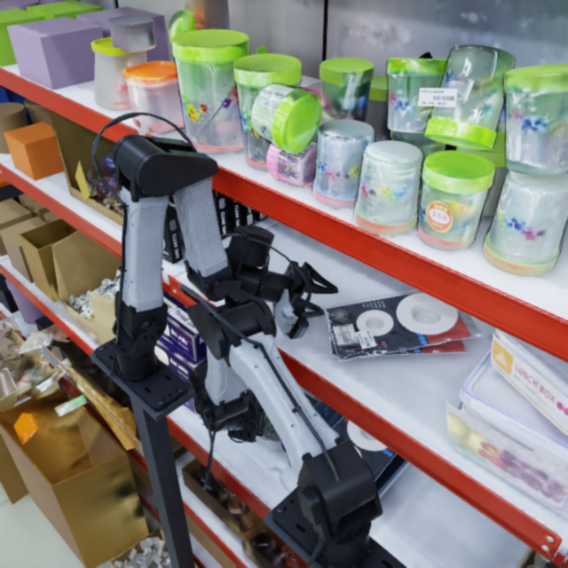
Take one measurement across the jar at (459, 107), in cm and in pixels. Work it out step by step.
True size: about 12.4 cm
Endpoints: (450, 144), (475, 44)
Apparent size = sqrt((475 - 450)^2 + (144 - 44)^2) = 103 px
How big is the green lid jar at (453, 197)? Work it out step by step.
True size: about 13.0 cm
Endpoints: (443, 251), (462, 151)
Apparent size = sqrt((462 - 443)^2 + (251 - 151)^2) = 102 px
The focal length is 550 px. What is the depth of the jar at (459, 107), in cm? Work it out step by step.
Depth = focal length * true size / apparent size = 550 * 12.4 / 103 = 66.2 cm
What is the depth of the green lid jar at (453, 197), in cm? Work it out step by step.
Depth = focal length * true size / apparent size = 550 * 13.0 / 102 = 70.1 cm
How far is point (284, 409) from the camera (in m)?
0.70
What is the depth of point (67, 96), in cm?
124.2
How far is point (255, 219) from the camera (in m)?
1.43
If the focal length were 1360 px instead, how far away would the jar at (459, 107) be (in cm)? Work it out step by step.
Depth = focal length * true size / apparent size = 1360 * 12.4 / 103 = 163.7 cm
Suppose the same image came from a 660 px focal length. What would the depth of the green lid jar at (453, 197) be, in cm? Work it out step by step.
Depth = focal length * true size / apparent size = 660 * 13.0 / 102 = 84.1 cm
